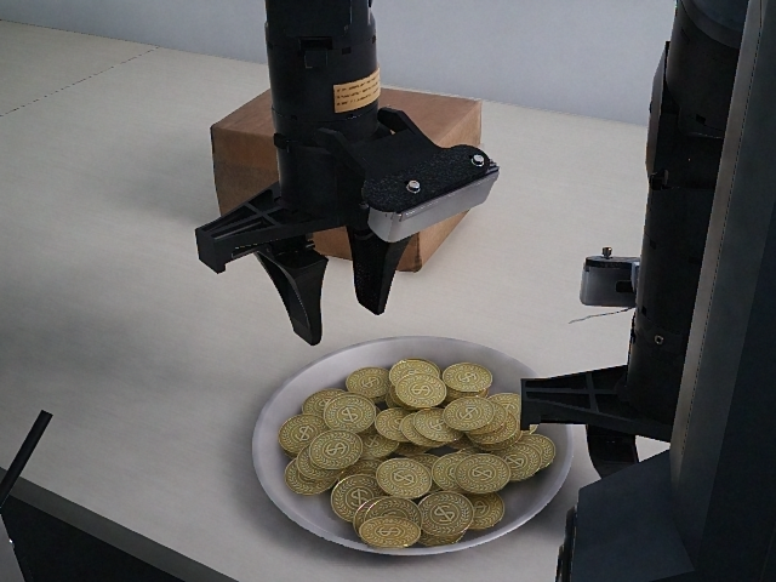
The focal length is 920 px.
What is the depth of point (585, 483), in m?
0.556
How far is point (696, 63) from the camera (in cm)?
33.3
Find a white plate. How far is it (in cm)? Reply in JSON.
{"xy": [313, 515], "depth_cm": 53.9}
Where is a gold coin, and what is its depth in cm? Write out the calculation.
Location: (399, 535)
Edge pixels: (358, 532), (420, 532)
Size in pixels = 420 − 358 = 62 px
Physical size ≈ 3.4 cm
Depth = focal length × physical size ÷ size in pixels = 920 × 3.4 ÷ 62 = 50.5 cm
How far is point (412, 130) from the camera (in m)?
0.471
